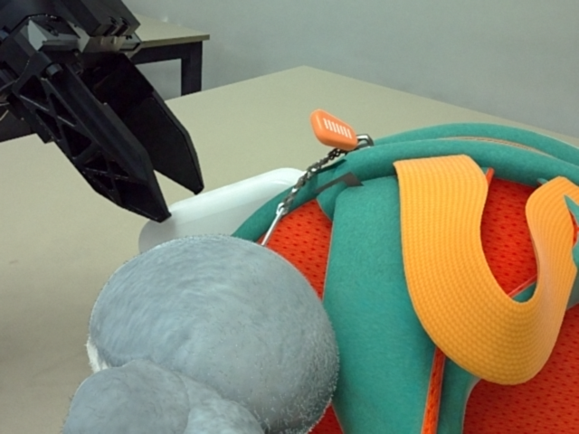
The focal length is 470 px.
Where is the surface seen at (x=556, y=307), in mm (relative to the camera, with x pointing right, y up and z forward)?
(69, -24, 123)

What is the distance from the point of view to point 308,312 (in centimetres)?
14.0

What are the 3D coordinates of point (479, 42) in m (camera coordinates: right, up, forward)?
(0.557, 0.512, 1.390)

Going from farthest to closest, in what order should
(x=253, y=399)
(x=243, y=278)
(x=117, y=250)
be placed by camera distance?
1. (x=117, y=250)
2. (x=243, y=278)
3. (x=253, y=399)

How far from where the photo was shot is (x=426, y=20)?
57.32 inches

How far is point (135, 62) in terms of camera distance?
1.363m

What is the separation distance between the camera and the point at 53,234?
1.667ft

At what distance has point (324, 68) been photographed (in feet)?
5.687

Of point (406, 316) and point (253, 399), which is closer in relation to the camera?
point (253, 399)

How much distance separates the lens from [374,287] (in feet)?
0.511

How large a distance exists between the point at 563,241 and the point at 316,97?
0.939 m

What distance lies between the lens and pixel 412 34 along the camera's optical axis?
149.7cm

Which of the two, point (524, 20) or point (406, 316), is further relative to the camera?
point (524, 20)

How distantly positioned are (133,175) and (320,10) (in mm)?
1634

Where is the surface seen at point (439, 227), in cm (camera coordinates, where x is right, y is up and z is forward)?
(4.0, -0.3, 12.5)

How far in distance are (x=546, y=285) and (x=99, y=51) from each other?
0.195 metres

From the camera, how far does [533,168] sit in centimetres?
15.7

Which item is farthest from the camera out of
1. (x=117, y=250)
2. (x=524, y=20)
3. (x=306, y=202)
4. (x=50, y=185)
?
(x=524, y=20)

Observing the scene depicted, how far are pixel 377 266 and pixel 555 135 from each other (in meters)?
0.979

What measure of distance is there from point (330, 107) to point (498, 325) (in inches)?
36.01

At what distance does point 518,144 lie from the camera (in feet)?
0.614

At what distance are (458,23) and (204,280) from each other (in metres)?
1.501
